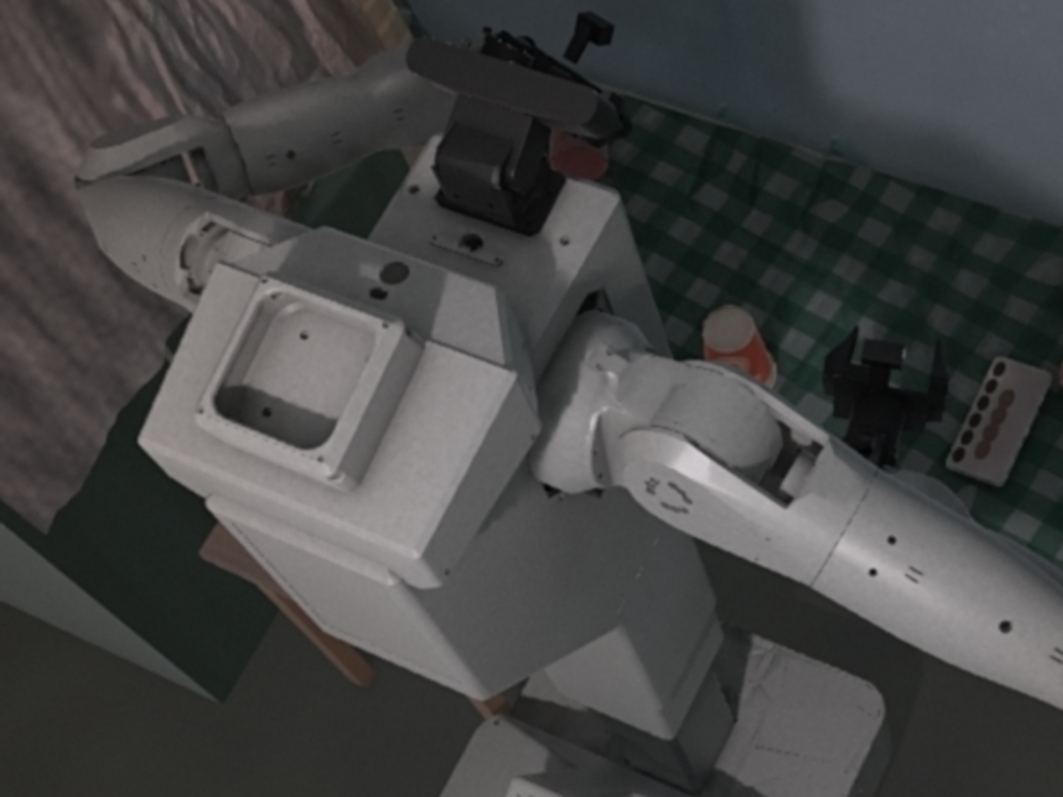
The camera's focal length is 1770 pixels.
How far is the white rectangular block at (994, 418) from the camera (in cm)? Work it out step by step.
Real size ≈ 7.2 cm
Endpoints: (971, 408), (1027, 433)
Apparent size = √((1027 − 971)² + (433 − 408)²) = 61 px
Distance from the camera = focal length × real size ÷ apparent size = 1770 × 7.2 ÷ 61 = 208.9 cm
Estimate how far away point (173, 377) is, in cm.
136.4
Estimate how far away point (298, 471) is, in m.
1.304
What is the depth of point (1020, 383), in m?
2.094
